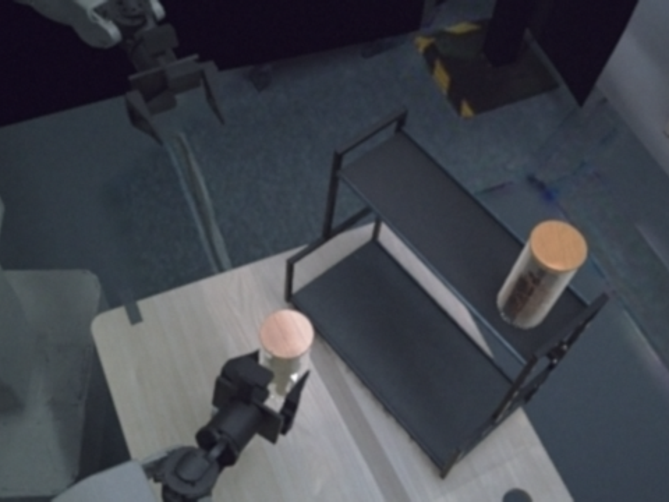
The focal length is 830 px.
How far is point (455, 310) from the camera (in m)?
1.44
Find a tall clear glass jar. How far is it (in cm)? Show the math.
Pixel: (521, 289)
Endpoints: (510, 276), (553, 302)
Apparent span = √((553 − 510)² + (302 − 276)²) = 50 px
Physical span ≈ 6.2 cm
Distance from the camera = focal length × physical span / apparent span = 830 × 6.2 / 50 = 102.9 cm
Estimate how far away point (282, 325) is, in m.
1.05
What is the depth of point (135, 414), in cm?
128.6
